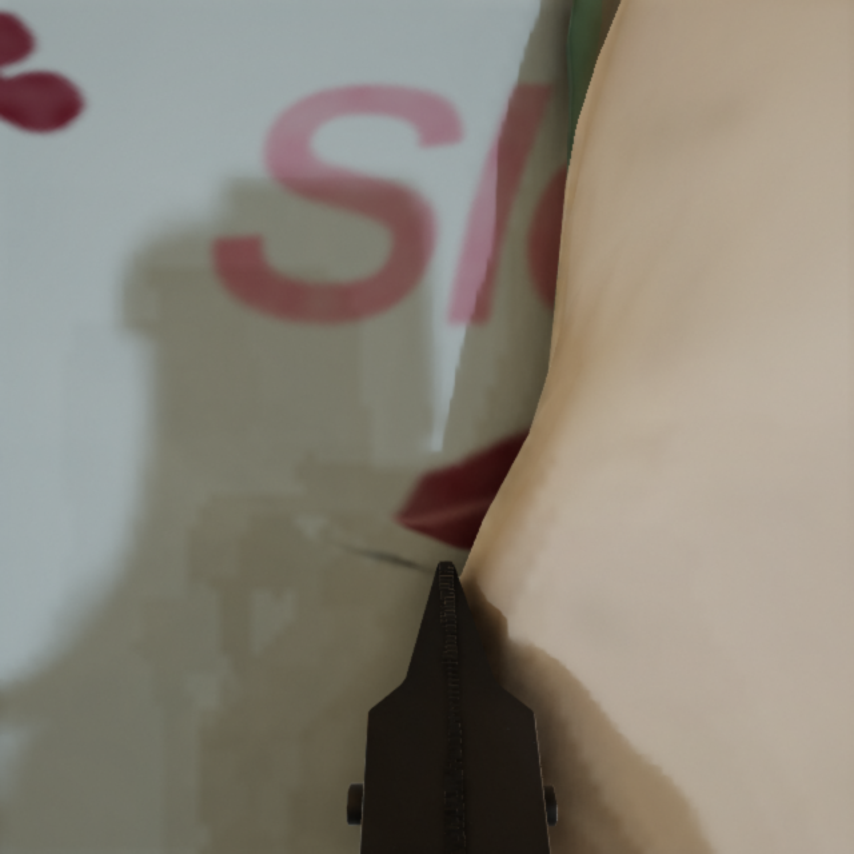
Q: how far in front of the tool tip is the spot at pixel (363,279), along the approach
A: 7.0 centimeters
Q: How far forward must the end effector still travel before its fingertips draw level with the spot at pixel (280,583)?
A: 1.3 centimeters
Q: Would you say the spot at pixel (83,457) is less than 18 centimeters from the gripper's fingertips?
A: yep
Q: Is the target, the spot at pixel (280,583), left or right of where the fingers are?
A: left
